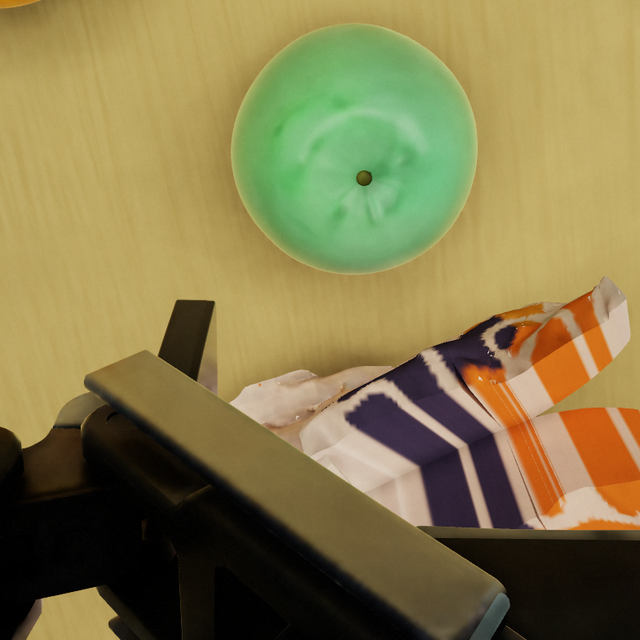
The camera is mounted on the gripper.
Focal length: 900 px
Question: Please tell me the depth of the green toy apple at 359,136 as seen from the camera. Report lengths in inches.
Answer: Around 9.9 in

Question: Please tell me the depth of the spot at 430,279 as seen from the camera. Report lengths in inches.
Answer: Around 13.7 in

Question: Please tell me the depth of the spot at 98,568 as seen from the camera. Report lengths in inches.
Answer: Around 4.5 in

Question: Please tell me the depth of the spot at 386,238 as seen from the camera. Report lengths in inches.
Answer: Around 10.4 in

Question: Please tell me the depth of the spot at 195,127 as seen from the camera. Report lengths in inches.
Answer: Around 12.7 in

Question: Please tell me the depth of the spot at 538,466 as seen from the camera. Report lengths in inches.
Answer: Around 11.2 in

